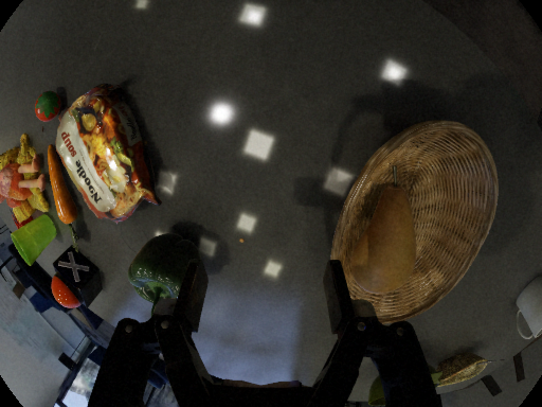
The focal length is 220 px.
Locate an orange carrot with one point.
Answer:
(65, 207)

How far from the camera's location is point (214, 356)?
1.519 ft

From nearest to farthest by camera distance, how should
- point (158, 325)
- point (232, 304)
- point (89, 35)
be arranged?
point (158, 325) → point (89, 35) → point (232, 304)

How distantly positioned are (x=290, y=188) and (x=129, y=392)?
20.2 cm

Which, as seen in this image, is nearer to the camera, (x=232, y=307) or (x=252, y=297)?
(x=252, y=297)

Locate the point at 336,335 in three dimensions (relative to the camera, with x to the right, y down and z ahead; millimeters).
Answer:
(114, 232, 329)

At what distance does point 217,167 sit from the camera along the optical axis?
214 mm

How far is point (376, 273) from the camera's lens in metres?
0.167

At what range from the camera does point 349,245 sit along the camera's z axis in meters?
0.205

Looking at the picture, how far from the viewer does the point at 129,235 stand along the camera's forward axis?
0.288 m

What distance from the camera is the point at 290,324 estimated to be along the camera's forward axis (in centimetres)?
32.7

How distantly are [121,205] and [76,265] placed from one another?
0.294 meters

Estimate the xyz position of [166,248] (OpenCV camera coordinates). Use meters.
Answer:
(-0.112, 0.048, 0.216)

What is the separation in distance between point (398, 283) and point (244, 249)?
0.174m

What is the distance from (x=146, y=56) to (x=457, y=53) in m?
0.304

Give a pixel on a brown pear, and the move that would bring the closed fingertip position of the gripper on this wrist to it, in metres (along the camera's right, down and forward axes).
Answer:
(380, 241), offset (0.096, -0.002, 0.040)

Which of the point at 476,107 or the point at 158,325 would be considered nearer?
the point at 158,325

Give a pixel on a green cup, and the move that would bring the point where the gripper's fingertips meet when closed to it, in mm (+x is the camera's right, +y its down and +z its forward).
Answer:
(39,227), offset (-514, 19, 167)

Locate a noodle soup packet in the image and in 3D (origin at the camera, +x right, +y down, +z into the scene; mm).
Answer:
(120, 164), at (-157, -40, 191)

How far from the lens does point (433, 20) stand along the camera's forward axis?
11.0 cm

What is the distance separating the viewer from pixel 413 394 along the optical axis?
0.049 metres

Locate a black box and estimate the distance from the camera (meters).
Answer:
(80, 283), 0.312 meters
